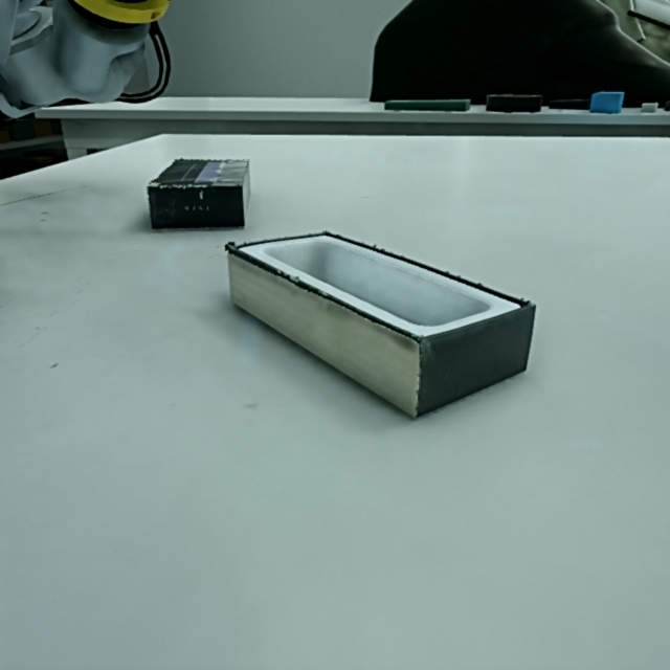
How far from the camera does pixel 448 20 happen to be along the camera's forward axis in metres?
1.111

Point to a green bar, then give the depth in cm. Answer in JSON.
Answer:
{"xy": [406, 105], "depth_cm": 97.9}

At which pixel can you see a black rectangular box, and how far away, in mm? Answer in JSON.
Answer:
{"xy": [216, 193], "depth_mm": 330}

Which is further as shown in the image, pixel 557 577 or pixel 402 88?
pixel 402 88

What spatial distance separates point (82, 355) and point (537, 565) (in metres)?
0.148

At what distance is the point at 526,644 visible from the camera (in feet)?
0.302

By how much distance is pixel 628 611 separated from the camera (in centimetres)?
9.8

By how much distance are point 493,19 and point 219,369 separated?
1126 millimetres

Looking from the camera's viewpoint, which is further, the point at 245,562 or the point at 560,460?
the point at 560,460

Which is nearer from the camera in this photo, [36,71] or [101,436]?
[101,436]

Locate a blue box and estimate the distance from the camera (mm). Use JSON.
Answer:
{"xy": [611, 104], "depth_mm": 908}

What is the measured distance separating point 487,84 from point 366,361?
3.665ft

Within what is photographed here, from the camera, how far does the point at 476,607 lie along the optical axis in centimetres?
9.8

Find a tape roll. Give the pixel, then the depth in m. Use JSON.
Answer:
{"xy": [519, 104], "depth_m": 0.928}

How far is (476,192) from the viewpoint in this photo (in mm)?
449

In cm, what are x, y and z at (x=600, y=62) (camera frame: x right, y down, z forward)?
(47.1, -48.4, 102.0)

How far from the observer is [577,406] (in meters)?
0.158

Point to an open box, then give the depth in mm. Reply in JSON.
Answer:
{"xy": [334, 297], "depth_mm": 169}

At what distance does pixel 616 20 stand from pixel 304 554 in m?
1.275

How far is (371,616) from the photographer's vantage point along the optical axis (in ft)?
0.317

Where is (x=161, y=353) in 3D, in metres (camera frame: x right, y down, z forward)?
(-0.057, 0.006, 0.188)

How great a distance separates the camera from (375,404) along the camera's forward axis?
0.159m
